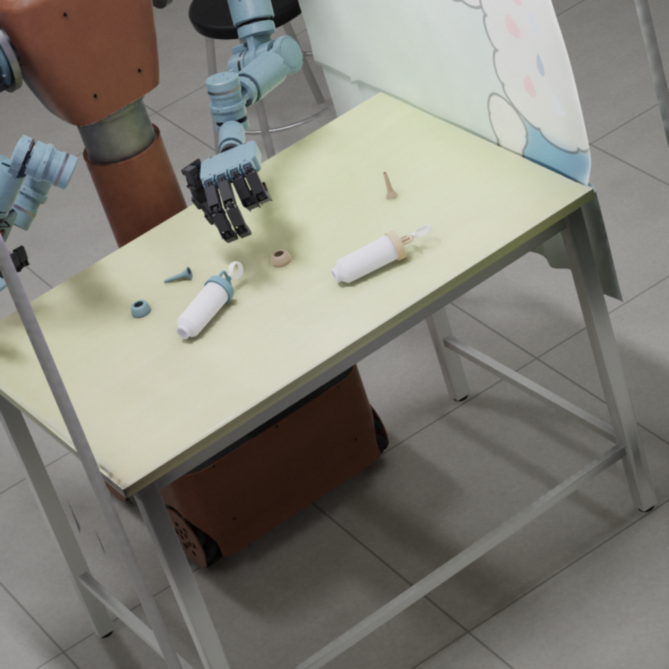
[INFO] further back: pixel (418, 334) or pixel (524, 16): Pixel (418, 334).
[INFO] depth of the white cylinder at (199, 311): 437 centimetres.
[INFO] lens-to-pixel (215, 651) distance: 432 centimetres.
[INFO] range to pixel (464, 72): 461 centimetres.
